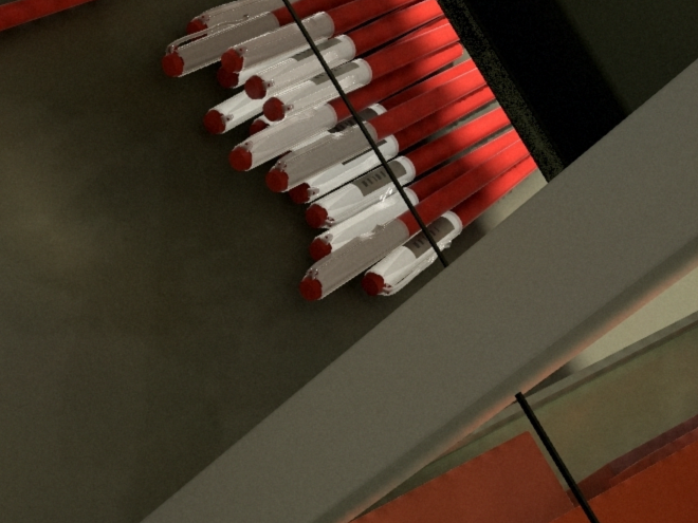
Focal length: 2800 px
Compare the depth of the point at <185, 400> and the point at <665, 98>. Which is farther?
the point at <185, 400>

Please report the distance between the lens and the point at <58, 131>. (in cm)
105.8cm

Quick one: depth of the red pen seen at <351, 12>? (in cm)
112.8cm

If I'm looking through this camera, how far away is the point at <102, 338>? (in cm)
102.8cm

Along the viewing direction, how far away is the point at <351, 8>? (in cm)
112.8cm

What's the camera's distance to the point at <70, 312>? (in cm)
102.6cm

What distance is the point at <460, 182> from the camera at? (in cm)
112.3cm

